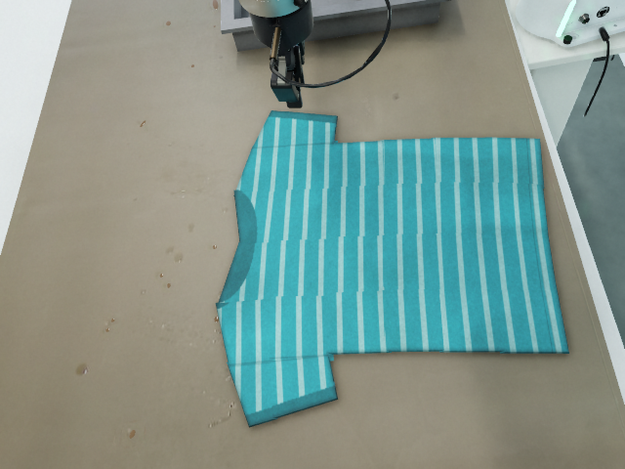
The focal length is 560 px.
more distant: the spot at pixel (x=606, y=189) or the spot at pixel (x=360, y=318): spot at pixel (x=606, y=189)
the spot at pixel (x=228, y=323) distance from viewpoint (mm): 712
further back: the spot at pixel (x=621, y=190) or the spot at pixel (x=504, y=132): spot at pixel (x=621, y=190)
